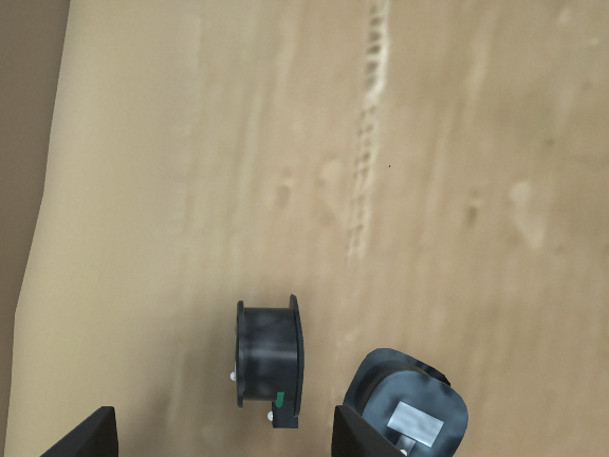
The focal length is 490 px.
Operator: How far is the black component at (275, 367) displaced sideways from the gripper fingers? Measure in cm. Number only. Use signs: + is right.
Robot: 1.5
Operator: How far is point (351, 345) displaced sideways from the gripper fingers? Measure in cm. Number only. Use signs: + is right.
Robot: 4.6
Operator: How far is point (530, 225) displaced sideways from the gripper fingers? Measure in cm. Number only. Use signs: + is right.
Robot: 11.2
